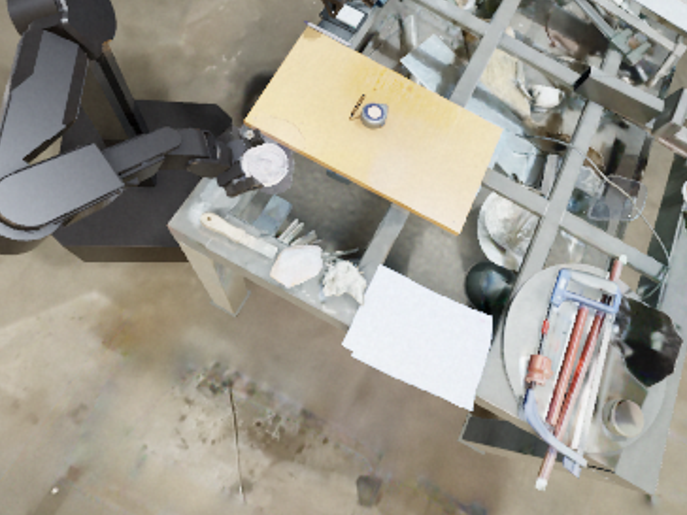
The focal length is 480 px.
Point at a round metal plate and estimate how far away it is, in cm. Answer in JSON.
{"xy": [527, 302], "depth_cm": 114.7}
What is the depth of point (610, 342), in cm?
115.0
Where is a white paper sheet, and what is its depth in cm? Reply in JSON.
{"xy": [401, 319], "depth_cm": 107.6}
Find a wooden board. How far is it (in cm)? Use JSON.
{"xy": [431, 157], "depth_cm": 121.1}
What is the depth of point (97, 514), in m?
1.615
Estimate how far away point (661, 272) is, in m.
1.252
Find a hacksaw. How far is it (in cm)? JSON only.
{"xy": [589, 280], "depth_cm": 116.4}
